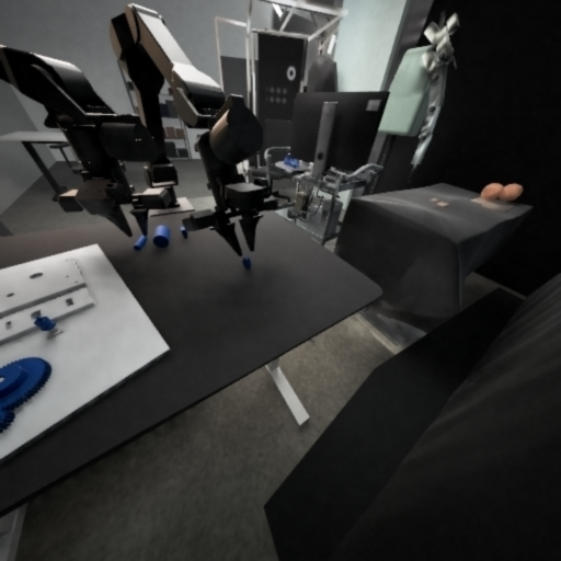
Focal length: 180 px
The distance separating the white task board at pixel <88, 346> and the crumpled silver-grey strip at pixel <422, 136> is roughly 83.9 in.
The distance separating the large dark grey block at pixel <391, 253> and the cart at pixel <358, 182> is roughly 21.3 in.
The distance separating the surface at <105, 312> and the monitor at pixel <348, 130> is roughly 50.4 in.
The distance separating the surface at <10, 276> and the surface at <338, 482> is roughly 46.2 in.
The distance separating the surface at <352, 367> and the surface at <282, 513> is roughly 27.5 in.
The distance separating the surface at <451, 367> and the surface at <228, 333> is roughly 59.5 in.
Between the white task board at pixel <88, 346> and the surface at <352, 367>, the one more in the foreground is the white task board at pixel <88, 346>.
